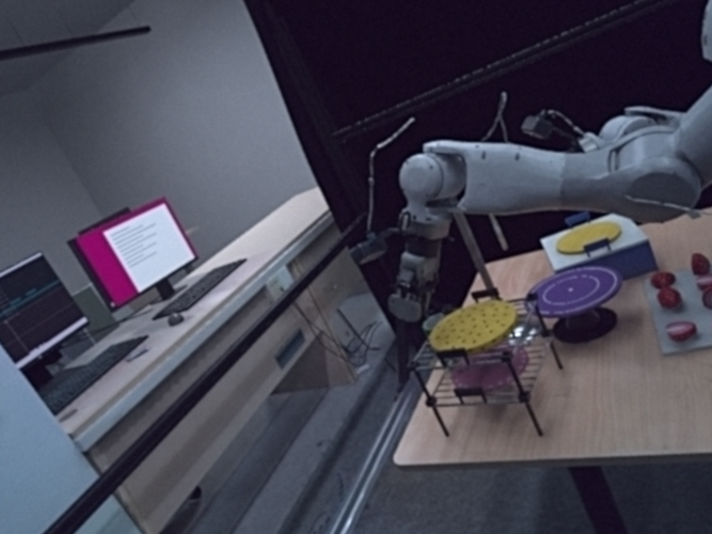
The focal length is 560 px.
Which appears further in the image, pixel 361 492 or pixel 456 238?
pixel 456 238

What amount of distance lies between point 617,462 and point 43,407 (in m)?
1.358

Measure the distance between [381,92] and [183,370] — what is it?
4.756 ft

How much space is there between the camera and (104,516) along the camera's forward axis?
150.5 centimetres

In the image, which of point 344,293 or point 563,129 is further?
point 344,293

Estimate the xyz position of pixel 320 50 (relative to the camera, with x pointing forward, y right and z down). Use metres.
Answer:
(2.313, -0.150, -0.903)

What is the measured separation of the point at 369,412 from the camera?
2.347 meters

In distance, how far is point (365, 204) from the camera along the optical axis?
7.833 ft

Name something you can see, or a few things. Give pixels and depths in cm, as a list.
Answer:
- white lid [558,261]: 126.6 cm
- cake stand [576,323]: 111.0 cm
- rack [473,390]: 91.5 cm
- utensil stand [477,256]: 117.0 cm

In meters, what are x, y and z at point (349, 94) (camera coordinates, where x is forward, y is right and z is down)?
(2.480, -0.032, -0.769)

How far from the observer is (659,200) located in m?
0.759

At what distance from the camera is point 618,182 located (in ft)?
2.524

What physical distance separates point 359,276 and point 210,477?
1.202 meters

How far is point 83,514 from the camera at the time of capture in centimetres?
113.9

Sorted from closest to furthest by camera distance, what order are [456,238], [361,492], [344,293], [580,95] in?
1. [361,492]
2. [580,95]
3. [456,238]
4. [344,293]

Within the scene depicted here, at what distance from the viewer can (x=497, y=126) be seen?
2326mm

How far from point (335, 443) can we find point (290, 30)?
1679 mm

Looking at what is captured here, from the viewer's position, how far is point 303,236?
2.569 metres
